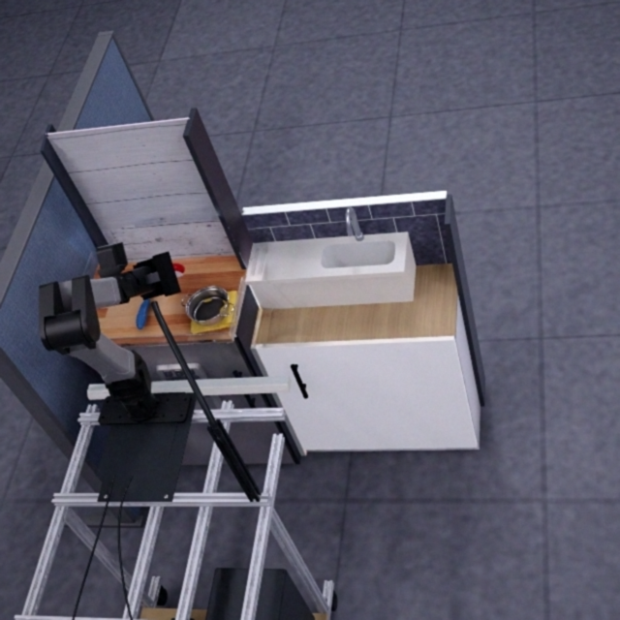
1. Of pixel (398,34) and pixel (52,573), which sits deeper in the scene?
Pixel (398,34)
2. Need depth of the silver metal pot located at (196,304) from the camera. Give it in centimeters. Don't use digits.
Two hundred twenty-two centimetres
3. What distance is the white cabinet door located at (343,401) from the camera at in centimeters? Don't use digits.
Two hundred thirty-nine centimetres
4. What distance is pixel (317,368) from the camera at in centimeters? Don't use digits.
Two hundred thirty centimetres
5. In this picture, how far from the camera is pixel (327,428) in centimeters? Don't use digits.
Two hundred fifty centimetres
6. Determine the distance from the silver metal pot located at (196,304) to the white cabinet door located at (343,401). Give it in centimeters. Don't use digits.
Forty-five centimetres
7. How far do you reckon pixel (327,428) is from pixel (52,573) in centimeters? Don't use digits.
Eighty-three centimetres
